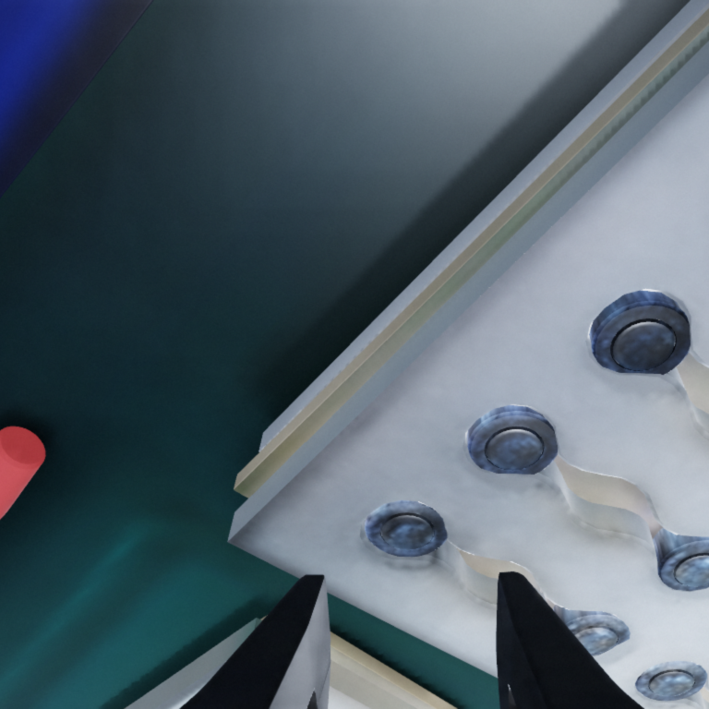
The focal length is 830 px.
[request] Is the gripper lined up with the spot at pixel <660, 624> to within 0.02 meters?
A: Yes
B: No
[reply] B: No
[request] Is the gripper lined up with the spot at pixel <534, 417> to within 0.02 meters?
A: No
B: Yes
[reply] A: No
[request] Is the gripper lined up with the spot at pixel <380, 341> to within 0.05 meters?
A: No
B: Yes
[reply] B: Yes
